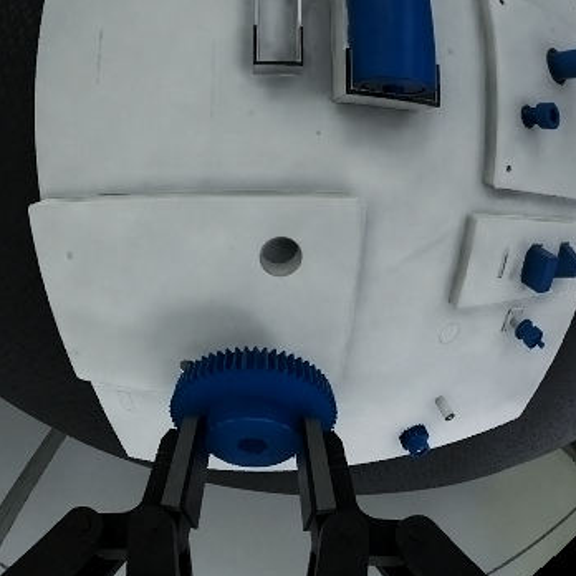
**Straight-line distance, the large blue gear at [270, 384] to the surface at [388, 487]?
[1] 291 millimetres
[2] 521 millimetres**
1

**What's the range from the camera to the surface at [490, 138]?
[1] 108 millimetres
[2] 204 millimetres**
1

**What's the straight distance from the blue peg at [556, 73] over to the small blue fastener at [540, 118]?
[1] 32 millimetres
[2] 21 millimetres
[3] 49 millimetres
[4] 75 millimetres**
3

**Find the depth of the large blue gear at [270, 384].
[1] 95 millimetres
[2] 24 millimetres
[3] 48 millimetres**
1

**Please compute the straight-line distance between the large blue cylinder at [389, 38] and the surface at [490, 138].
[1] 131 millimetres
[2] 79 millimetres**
2

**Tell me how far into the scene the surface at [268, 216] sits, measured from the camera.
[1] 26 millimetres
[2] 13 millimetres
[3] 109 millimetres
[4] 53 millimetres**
3

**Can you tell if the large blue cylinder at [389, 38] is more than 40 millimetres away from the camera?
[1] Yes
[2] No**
1

